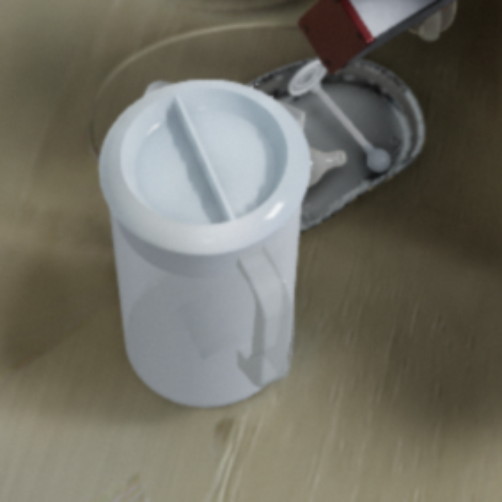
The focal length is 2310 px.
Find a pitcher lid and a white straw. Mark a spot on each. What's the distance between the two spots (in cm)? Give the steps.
Pitcher lid: pixel (178, 139), depth ≈ 149.7 cm
White straw: pixel (311, 71), depth ≈ 174.4 cm
Offset in the image plane ≈ 11.4 cm
Depth offset = 174.4 − 149.7 = 24.7 cm
Total distance = √(offset in the image plane² + depth offset²) = √(11.4² + 24.7²) = 27.2 cm
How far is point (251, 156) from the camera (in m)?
1.485
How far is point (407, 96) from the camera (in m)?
1.742
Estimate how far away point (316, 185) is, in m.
1.718
